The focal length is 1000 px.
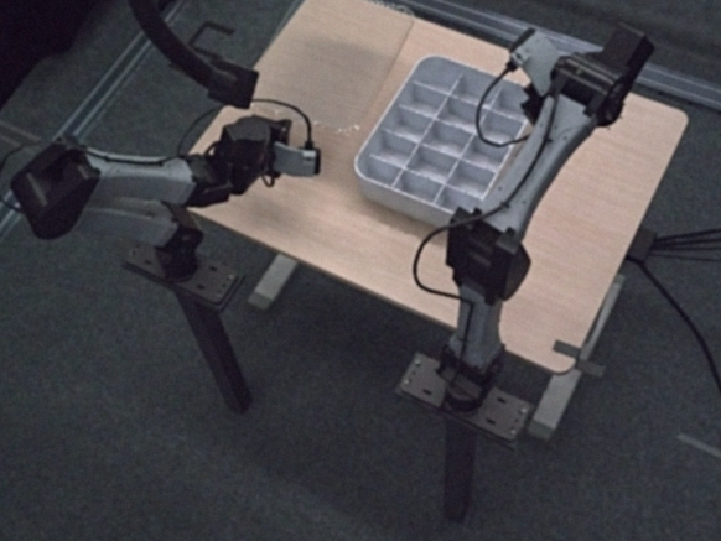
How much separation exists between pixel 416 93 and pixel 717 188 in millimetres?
994

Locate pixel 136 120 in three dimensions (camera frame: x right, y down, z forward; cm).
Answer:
(-60.2, -40.3, 270.3)

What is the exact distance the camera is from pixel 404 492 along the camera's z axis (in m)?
2.139

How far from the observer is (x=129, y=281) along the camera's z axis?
2.448 m

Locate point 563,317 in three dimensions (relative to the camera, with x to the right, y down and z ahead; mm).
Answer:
(336, 78, 1657)

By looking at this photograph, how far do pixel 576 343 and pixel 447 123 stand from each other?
0.465 metres

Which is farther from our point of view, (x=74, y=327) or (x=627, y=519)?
(x=74, y=327)

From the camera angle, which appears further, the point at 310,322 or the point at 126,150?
the point at 126,150

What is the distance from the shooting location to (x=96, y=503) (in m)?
2.169

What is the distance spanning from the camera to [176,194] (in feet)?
5.026

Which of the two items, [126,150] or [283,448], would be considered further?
[126,150]

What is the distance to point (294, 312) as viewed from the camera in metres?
2.376

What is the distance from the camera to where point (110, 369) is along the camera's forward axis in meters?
2.330

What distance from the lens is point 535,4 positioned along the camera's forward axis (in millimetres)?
2831

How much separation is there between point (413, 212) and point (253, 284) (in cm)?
77.1

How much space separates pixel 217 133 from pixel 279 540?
85.8 centimetres

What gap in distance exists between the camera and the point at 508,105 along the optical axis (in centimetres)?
186.8
